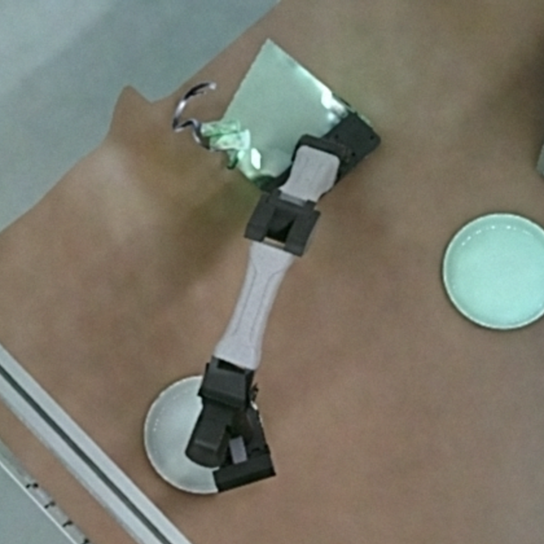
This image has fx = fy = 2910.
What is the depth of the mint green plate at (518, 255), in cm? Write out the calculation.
Physical size ≈ 18.4 cm
Edge pixels: (502, 214), (502, 328)
Size in the image = 328 - 214 = 114 px
Distance from the camera = focal length · physical size / size in the image = 2910 · 18.4 / 114 = 469.7 cm
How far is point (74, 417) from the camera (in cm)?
455.9
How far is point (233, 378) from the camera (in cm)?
423.3
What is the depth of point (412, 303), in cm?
458.5
